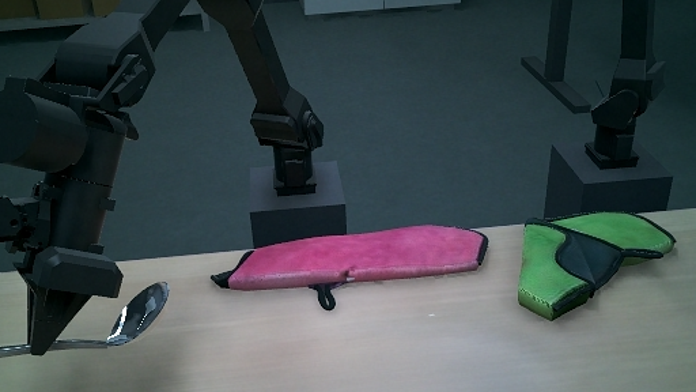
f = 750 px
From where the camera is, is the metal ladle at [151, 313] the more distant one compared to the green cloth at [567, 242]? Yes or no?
No.
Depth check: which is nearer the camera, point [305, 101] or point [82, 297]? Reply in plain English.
Of point [305, 101] and point [82, 297], the camera is closer to point [82, 297].
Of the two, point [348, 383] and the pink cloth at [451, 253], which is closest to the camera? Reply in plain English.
Between point [348, 383] and the pink cloth at [451, 253], the lens is nearest to point [348, 383].
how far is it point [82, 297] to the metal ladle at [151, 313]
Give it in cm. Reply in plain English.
A string stretched from point [82, 297] to the metal ladle at [151, 313] would measure 8.6 centimetres.
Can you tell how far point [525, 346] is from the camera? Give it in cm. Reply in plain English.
In this image, the depth of point [525, 346] is roughly 81.0 centimetres.
